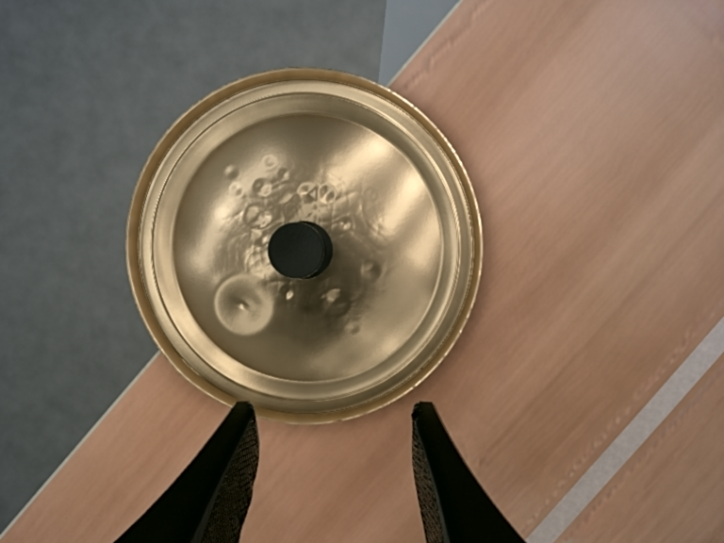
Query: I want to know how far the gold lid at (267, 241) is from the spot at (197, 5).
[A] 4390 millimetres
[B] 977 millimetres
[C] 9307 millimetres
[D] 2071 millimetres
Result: B
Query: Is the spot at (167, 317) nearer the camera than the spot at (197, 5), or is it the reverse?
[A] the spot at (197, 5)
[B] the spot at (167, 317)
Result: B
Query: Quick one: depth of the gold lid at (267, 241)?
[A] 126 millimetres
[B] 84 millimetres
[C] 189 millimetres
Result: C
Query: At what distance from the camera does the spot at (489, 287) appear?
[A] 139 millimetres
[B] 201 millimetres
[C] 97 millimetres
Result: B
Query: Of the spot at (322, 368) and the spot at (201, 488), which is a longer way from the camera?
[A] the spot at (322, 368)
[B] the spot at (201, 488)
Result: A
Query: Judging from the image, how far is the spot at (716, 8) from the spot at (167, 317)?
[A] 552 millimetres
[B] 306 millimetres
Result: B
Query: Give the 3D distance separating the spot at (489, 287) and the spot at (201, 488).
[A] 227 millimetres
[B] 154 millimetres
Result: B
